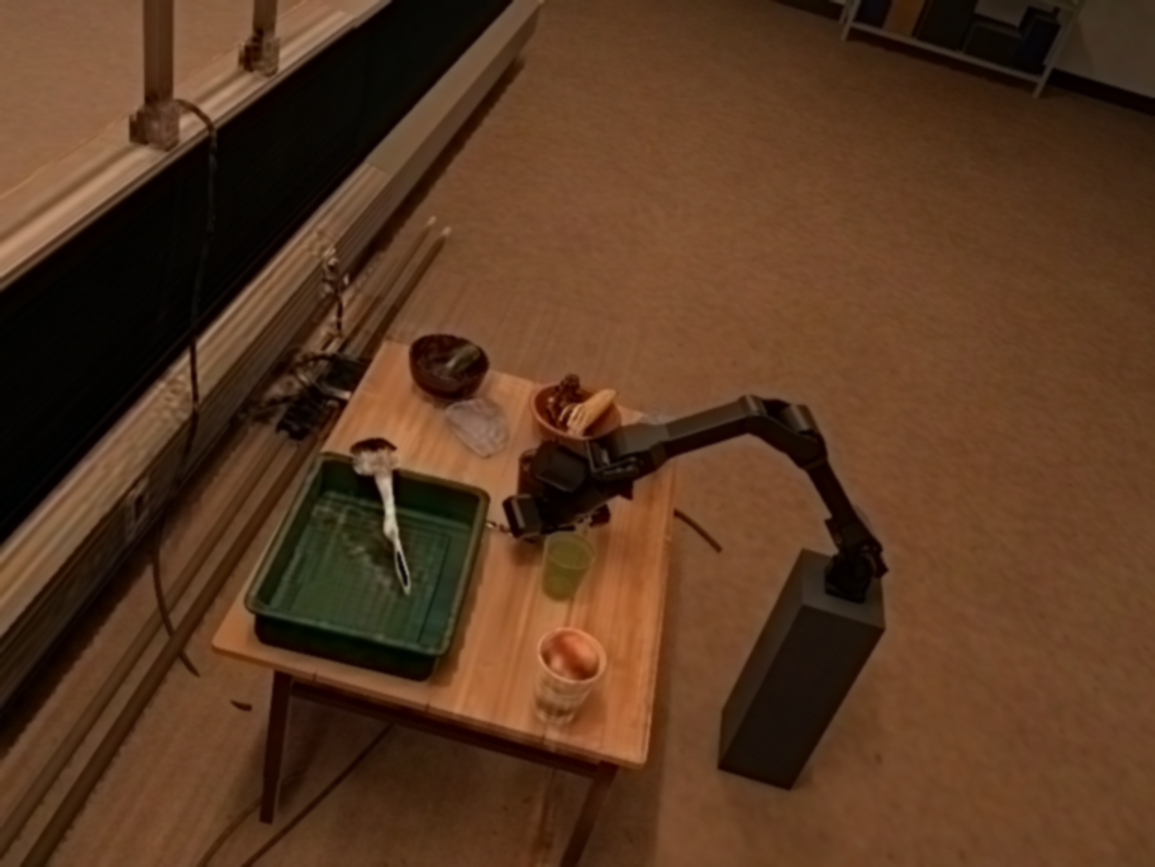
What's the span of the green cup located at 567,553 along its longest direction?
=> ~0.10 m
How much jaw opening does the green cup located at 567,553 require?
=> ~0.07 m
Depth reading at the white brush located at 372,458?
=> ~1.61 m
